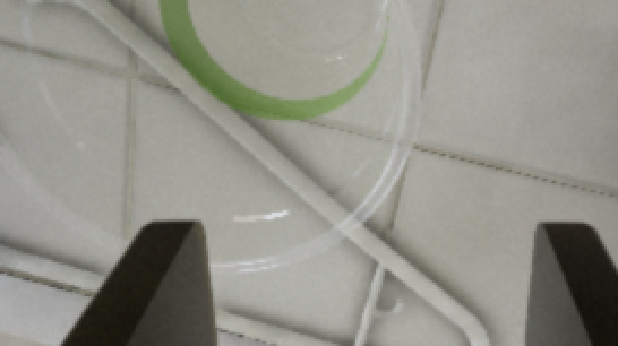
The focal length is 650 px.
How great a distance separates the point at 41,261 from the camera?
0.312 metres

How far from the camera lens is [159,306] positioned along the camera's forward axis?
64 millimetres

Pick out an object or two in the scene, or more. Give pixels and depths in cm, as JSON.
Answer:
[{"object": "clear plastic cup", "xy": [177, 78], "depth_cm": 20.1}, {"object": "plastic clothes hanger", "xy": [84, 281], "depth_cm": 30.8}]

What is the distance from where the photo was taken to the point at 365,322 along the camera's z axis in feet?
0.921

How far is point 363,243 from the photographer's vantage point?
0.262 m

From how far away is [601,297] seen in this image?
5.7 centimetres

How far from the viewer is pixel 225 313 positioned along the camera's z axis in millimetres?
301

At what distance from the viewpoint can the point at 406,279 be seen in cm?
26.4
